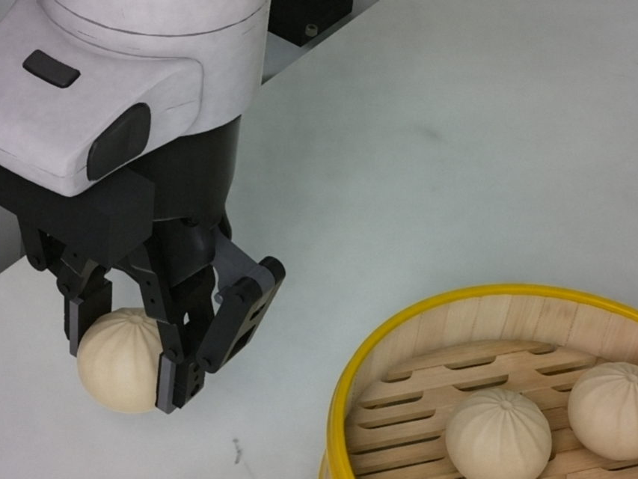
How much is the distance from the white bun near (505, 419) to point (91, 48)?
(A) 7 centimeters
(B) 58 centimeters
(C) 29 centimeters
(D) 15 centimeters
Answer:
C
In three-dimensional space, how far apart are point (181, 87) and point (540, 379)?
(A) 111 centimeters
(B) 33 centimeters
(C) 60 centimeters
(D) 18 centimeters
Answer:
B
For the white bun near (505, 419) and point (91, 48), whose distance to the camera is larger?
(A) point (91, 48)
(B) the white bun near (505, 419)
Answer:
B
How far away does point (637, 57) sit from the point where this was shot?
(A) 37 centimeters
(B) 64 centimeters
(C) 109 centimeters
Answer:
C
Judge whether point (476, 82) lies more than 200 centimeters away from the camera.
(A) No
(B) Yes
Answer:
A
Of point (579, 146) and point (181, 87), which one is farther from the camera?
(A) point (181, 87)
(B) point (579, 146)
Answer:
B
